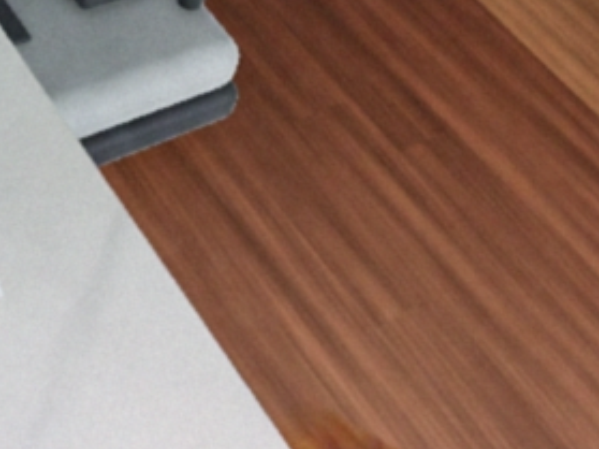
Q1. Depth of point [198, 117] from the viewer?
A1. The depth is 159 cm.

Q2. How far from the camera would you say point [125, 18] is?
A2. Somewhere near 151 cm.

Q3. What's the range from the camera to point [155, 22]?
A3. Roughly 152 cm.

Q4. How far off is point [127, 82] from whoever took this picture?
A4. It's 145 cm away.

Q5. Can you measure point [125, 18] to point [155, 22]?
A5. 4 cm or so.

